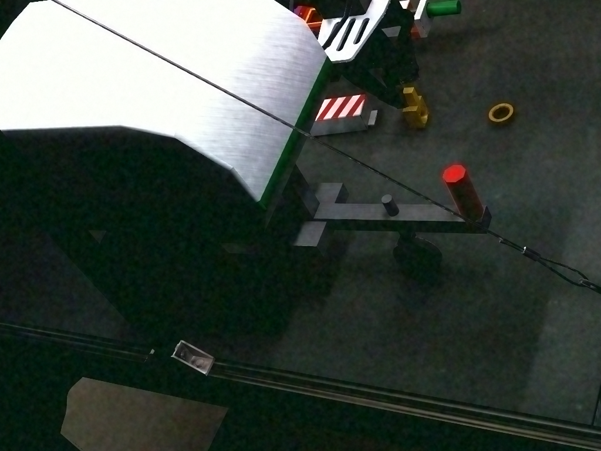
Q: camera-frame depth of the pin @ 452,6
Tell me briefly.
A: Around 43.3 inches.
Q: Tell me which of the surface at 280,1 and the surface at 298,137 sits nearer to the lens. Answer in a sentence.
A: That's the surface at 298,137.
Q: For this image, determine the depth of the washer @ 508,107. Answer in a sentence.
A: I'd say 40.6 inches.
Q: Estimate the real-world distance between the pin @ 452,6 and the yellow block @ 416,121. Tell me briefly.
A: 5.4 inches or so.
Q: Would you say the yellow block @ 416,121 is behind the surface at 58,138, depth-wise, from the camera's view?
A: Yes
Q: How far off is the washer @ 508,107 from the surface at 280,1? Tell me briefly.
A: About 9.8 inches.
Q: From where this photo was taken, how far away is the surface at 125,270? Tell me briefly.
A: Approximately 38.4 inches.
